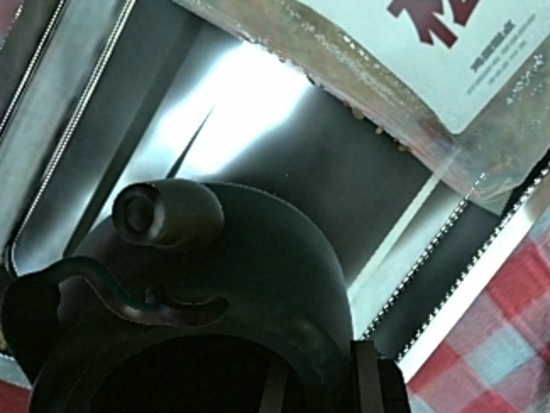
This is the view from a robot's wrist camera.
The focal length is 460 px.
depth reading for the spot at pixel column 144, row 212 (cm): 9.7
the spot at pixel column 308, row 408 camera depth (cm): 11.8
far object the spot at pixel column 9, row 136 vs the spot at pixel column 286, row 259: spot at pixel column 9, row 136
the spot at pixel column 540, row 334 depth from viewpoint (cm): 21.4
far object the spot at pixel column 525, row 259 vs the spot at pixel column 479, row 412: spot at pixel column 479, row 412
